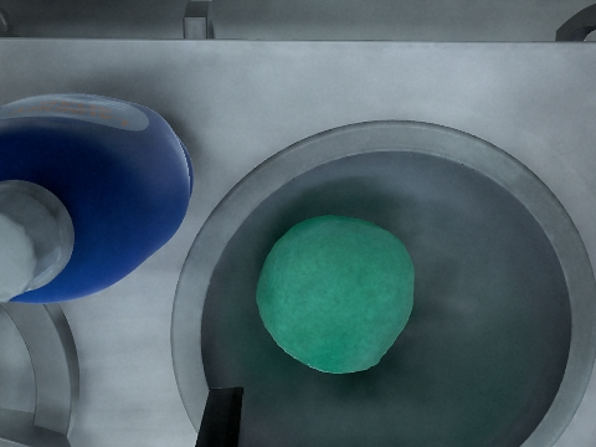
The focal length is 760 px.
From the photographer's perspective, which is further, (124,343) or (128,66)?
(124,343)

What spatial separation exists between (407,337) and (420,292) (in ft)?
0.07

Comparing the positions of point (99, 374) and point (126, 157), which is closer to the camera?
point (126, 157)

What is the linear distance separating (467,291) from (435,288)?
1.5 cm

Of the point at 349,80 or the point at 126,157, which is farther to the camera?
the point at 349,80

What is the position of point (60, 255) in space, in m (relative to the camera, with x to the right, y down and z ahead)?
(-0.052, 0.007, 0.166)

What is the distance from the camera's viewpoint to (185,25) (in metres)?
0.38

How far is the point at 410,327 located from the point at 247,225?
0.10m

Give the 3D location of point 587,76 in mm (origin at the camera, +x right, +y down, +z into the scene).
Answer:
(106, -54, 277)

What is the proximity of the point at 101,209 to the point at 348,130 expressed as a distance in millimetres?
121

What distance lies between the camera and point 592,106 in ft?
0.92

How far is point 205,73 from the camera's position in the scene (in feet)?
0.88

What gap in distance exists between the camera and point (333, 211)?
336 mm

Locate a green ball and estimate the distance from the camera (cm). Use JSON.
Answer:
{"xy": [330, 301], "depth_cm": 29.2}

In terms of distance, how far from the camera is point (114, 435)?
0.966 feet

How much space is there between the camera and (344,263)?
0.29 metres

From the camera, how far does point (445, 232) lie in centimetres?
33.9

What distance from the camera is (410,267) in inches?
12.19
